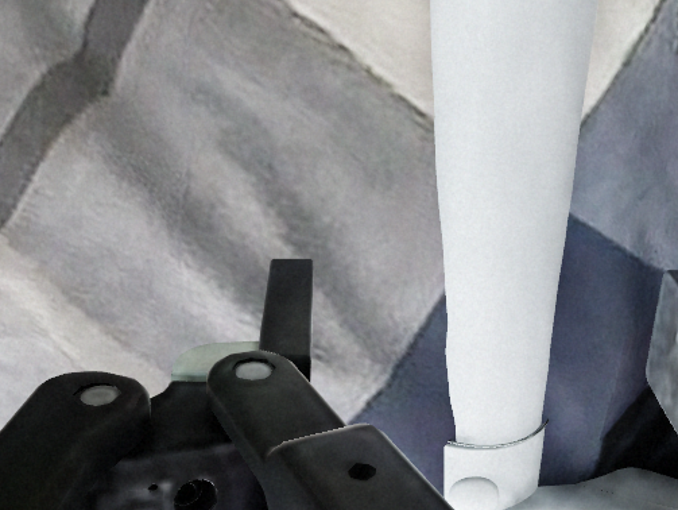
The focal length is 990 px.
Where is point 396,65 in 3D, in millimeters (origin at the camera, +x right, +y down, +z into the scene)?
(10, -32, 171)

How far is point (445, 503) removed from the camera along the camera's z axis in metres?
0.092

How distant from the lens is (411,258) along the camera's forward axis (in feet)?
0.586

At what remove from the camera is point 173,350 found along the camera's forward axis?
0.188 meters

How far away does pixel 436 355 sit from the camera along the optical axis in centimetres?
18.5

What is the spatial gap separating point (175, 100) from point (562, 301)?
3.19 inches

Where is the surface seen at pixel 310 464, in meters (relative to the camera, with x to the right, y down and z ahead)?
(-0.003, 0.021, 0.096)

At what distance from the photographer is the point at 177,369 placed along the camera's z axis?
13.3 centimetres

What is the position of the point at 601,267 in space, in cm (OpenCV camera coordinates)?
(5.0, 0.3, 18.7)

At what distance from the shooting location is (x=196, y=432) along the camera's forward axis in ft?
0.393

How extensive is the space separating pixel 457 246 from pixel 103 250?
6.6 centimetres

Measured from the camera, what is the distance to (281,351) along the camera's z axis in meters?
0.133

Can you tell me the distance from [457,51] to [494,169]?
21 millimetres

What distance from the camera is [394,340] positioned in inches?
7.22

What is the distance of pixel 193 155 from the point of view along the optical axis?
181mm
